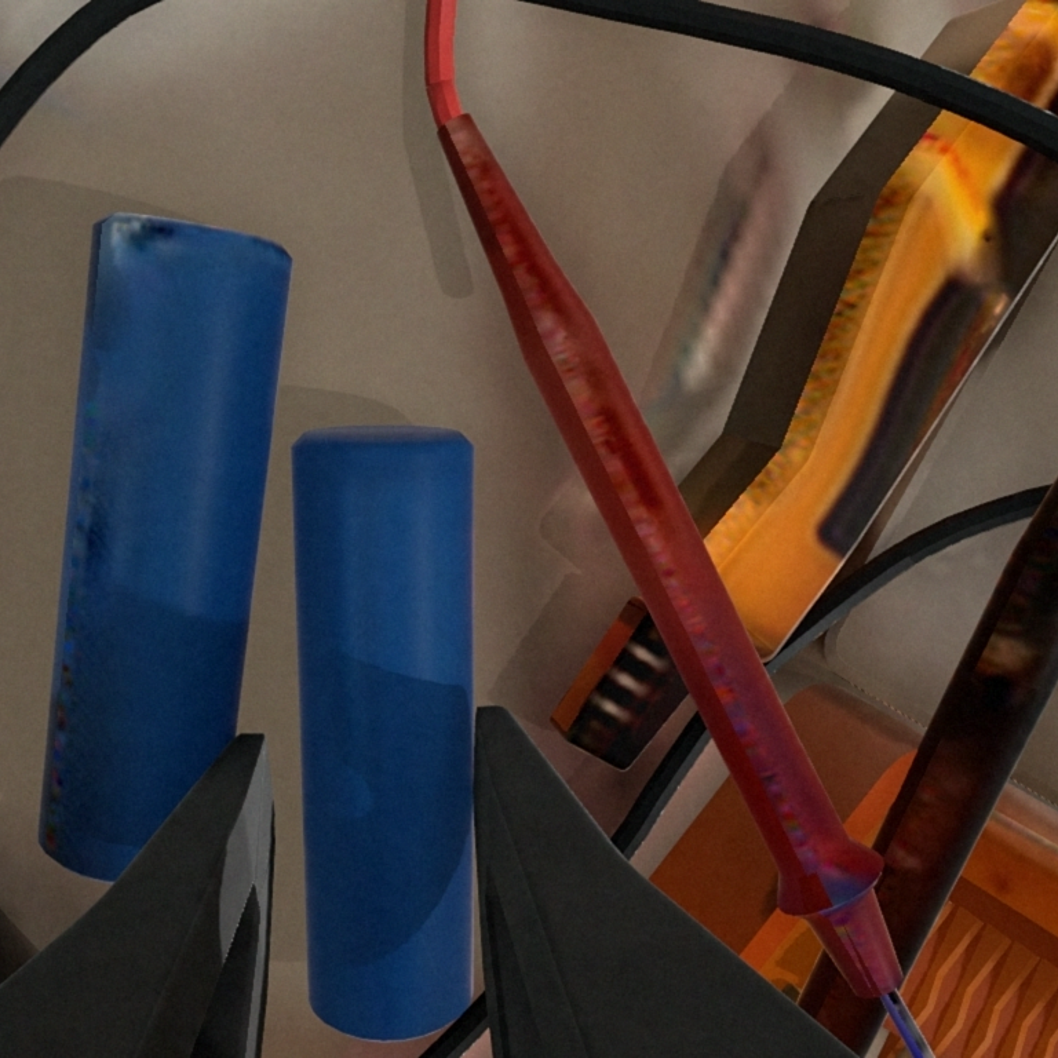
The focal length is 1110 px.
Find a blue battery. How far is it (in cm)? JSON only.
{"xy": [390, 788], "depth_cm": 11.0}
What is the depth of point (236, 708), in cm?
11.0
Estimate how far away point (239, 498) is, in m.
0.102
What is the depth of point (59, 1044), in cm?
6.3
